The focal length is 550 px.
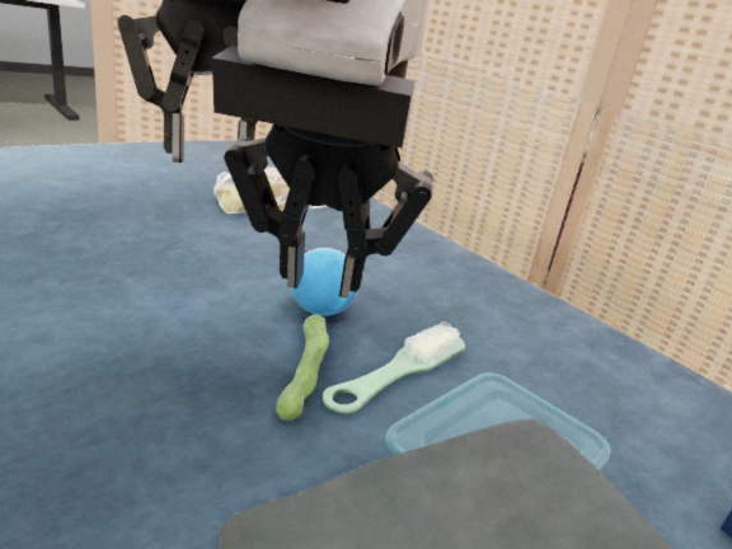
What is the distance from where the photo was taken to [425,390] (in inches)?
16.95

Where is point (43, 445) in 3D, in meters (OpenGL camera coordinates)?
(-0.189, -0.100, -0.333)

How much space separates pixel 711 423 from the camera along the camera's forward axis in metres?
0.444

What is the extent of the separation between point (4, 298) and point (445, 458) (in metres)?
0.378

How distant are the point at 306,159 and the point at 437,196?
70.0cm

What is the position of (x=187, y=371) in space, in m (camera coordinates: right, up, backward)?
(-0.131, -0.072, -0.412)

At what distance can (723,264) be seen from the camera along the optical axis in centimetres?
68.2

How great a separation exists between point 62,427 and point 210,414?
0.281 ft

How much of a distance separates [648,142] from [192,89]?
79.0 centimetres

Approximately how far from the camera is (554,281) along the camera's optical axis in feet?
2.885

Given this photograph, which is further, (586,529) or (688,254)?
(688,254)

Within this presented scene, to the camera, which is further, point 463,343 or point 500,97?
point 500,97

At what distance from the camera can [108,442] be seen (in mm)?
341

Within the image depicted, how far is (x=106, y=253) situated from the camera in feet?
1.837

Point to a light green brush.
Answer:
[416, 360]

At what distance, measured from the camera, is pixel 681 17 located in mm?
674

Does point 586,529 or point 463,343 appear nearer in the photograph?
point 586,529

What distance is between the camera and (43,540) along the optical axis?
0.917 feet
